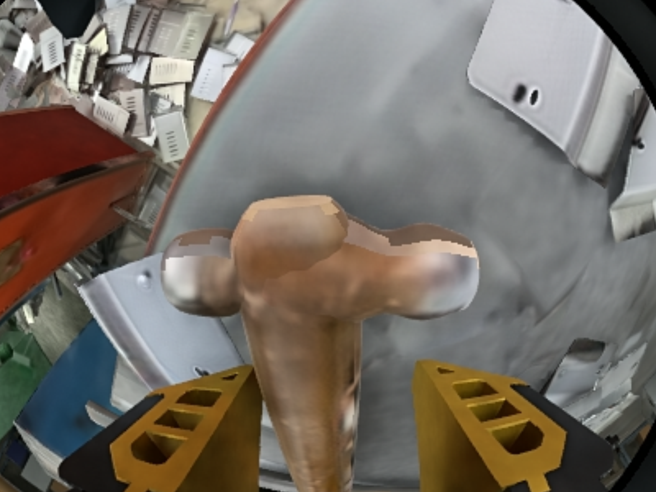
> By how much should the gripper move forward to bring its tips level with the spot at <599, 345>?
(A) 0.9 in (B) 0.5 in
B
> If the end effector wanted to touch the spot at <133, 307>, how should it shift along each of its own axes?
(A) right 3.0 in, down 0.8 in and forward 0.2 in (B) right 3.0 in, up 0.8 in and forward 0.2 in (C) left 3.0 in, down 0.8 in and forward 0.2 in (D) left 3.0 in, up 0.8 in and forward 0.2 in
D
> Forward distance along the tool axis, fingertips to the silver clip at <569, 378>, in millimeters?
12 mm
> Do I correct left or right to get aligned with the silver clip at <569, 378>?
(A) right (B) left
A
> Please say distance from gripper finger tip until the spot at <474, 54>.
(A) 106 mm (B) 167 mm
A
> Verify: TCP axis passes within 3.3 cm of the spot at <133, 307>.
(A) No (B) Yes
A
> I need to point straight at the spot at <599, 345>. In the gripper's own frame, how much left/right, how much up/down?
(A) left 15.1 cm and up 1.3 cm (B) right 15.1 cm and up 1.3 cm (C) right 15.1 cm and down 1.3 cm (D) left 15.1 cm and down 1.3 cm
C
